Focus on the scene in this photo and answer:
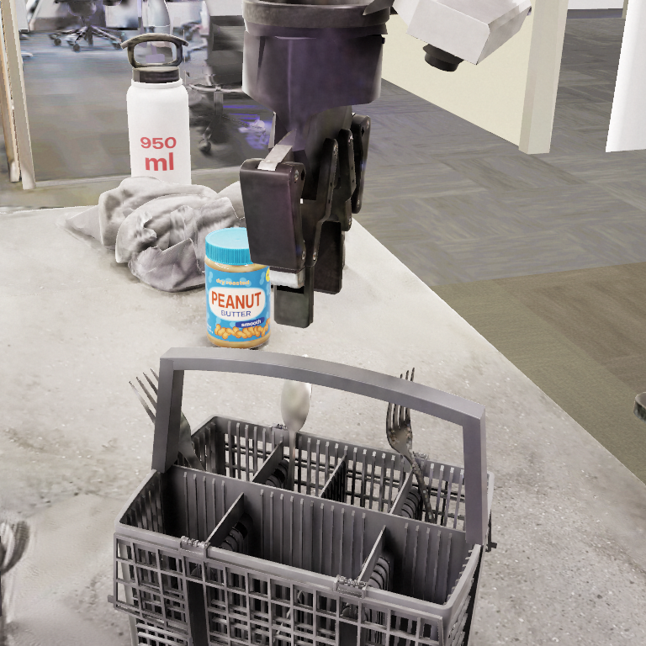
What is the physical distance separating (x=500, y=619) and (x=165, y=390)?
302 millimetres

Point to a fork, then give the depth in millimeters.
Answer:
(397, 436), 663 millimeters

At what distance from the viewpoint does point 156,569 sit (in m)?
0.59

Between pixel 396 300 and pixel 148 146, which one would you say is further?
pixel 148 146

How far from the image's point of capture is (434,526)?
1.959 feet

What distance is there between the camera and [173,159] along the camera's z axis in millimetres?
1415

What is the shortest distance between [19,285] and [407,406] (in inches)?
32.49

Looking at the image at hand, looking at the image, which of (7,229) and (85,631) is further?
(7,229)

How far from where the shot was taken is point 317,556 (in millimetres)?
639

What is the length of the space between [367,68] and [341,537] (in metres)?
0.31

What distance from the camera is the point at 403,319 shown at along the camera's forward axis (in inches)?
46.00

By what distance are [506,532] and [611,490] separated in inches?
4.87

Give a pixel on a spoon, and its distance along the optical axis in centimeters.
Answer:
(290, 406), 68.2 centimeters

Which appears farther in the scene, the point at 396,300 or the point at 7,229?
the point at 7,229

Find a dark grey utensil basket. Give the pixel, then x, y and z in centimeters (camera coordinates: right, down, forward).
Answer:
[347,569], at (1.7, 16.6, 63.5)

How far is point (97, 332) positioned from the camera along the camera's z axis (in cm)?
111.1

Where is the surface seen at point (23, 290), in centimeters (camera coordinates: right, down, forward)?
(-39.1, -4.2, 122.9)

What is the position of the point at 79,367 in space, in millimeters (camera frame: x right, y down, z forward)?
(-267, 48, 1032)

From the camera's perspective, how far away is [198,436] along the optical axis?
0.70 m

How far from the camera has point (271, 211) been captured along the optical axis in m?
0.47

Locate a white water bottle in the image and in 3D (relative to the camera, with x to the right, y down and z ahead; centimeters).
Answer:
(166, 118), at (-23.1, -30.1, 138.4)
